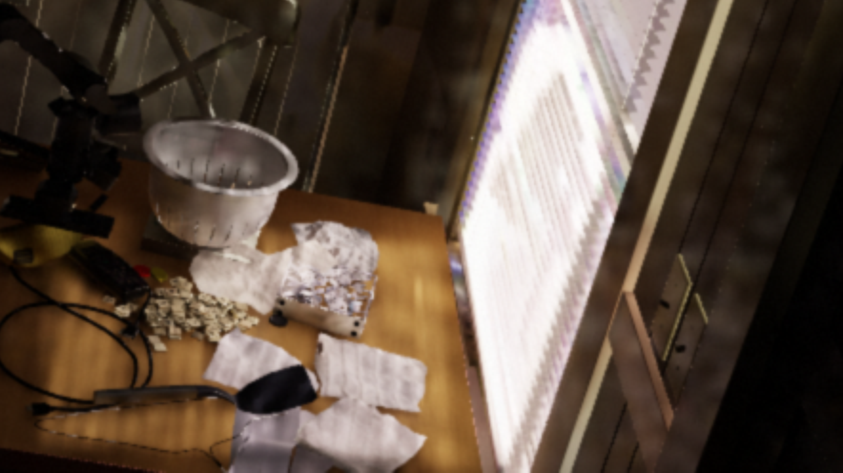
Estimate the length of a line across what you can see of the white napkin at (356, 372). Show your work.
Physical size ≈ 18.2 cm
Endpoints: (314, 362), (424, 390)
Size in pixels = sqrt((424 - 314)^2 + (390 - 362)^2) = 114 px
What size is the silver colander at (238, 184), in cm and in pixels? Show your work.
Physical size ≈ 23.8 cm
Endpoints: (149, 184), (291, 184)
Size in pixels = 291 - 149 = 142 px
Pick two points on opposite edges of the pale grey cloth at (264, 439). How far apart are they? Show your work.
Physical size ≈ 9.2 cm
Endpoints: (233, 439), (293, 439)
Size in pixels = 293 - 233 = 60 px
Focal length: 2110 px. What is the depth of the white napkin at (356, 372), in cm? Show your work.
Depth = focal length * physical size / size in pixels = 2110 * 18.2 / 114 = 336.9 cm
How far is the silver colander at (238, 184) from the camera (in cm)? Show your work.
Depth = focal length * physical size / size in pixels = 2110 * 23.8 / 142 = 353.6 cm
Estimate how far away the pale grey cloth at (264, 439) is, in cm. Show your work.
Depth = focal length * physical size / size in pixels = 2110 * 9.2 / 60 = 323.5 cm
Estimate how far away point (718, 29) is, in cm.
264.1
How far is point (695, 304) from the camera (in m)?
2.537
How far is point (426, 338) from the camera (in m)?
3.549
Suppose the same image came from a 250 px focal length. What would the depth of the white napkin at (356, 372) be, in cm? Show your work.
Depth = focal length * physical size / size in pixels = 250 * 18.2 / 114 = 39.9 cm
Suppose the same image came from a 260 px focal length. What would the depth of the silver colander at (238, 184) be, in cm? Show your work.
Depth = focal length * physical size / size in pixels = 260 * 23.8 / 142 = 43.6 cm
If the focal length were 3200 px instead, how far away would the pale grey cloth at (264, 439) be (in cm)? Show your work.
Depth = focal length * physical size / size in pixels = 3200 * 9.2 / 60 = 490.7 cm
